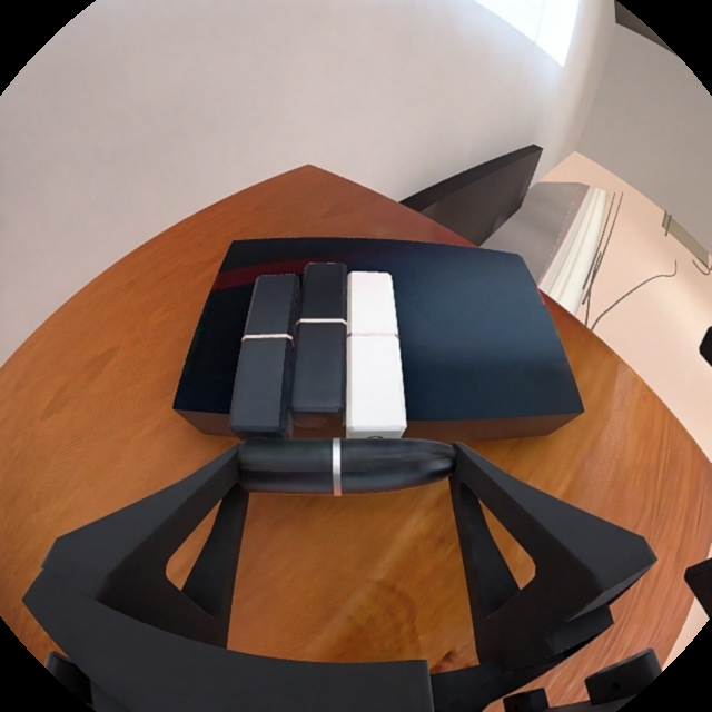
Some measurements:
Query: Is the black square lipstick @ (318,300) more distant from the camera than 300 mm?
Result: no
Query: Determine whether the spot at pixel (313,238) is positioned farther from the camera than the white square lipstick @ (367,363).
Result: yes
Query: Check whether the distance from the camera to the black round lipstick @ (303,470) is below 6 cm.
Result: no
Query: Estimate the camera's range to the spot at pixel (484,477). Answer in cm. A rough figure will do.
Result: 8
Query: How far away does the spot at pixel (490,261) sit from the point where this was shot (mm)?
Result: 179
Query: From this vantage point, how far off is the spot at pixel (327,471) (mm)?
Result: 91
